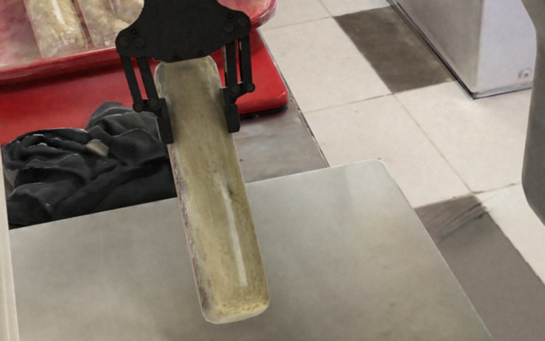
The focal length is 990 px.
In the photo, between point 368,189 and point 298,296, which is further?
point 368,189

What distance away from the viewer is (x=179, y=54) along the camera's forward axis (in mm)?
649

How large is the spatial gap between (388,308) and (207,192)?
0.152 metres

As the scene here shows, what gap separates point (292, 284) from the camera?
2.317ft

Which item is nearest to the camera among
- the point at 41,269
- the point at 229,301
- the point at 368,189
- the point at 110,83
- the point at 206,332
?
the point at 229,301

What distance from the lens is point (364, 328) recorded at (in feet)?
2.190

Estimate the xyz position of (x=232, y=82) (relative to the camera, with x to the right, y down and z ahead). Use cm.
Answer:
(-2.7, -5.9, 66.1)

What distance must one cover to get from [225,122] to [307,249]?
127mm

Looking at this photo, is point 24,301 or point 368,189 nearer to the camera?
point 24,301

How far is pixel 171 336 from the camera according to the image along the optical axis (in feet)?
2.199

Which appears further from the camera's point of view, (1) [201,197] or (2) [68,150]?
(2) [68,150]

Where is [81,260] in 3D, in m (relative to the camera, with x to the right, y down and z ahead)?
(-0.143, 0.067, 0.738)

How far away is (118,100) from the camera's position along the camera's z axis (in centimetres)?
93.1

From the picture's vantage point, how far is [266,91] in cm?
93.1

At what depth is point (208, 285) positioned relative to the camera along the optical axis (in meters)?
0.628

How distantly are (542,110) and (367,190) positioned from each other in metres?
0.200

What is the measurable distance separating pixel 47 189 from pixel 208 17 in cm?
24.2

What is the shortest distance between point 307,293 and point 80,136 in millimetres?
280

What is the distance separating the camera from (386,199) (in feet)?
2.559

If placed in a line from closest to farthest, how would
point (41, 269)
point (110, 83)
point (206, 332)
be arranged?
point (206, 332), point (41, 269), point (110, 83)

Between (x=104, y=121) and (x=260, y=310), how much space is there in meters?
0.307

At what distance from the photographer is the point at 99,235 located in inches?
29.96

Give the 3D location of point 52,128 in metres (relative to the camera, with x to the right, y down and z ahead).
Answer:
(-0.200, -0.038, 0.898)
